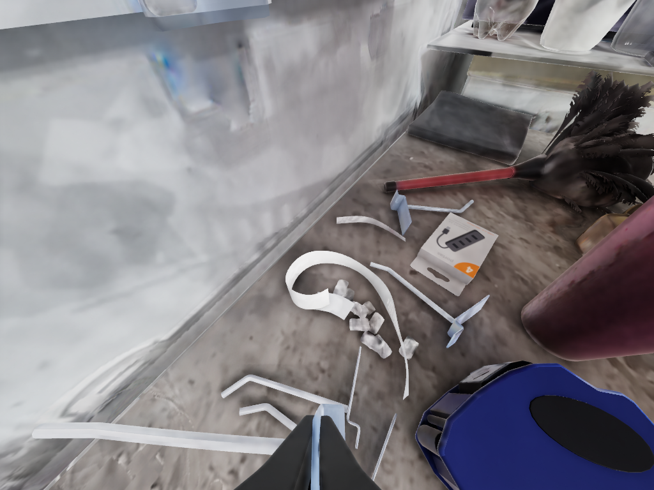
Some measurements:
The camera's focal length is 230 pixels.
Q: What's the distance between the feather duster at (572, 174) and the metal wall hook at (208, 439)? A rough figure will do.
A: 46cm
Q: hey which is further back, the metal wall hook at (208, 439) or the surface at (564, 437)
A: The surface at (564, 437)
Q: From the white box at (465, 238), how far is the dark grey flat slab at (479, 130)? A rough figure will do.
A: 29cm
